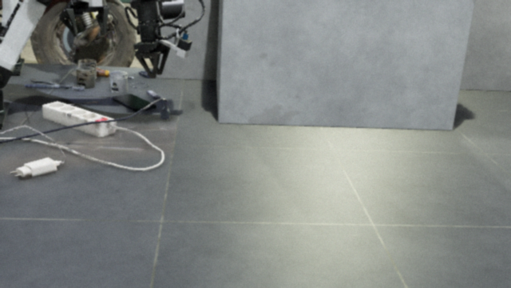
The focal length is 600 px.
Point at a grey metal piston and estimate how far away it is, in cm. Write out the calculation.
Position in the image: (118, 77)
Endpoints: (118, 70), (118, 93)
Apparent span = 93 − 70 = 23 px
Actual span ≈ 7.3 cm
Distance = focal length × actual span / apparent span = 600 × 7.3 / 23 = 190.4 cm
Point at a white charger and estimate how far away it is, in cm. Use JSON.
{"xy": [45, 162], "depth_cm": 129.9}
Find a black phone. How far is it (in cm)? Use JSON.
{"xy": [132, 102], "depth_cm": 179.3}
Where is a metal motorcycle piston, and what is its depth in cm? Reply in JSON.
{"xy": [85, 74], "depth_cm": 192.8}
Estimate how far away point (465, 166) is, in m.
1.491
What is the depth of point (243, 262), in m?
1.014
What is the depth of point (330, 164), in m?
1.451
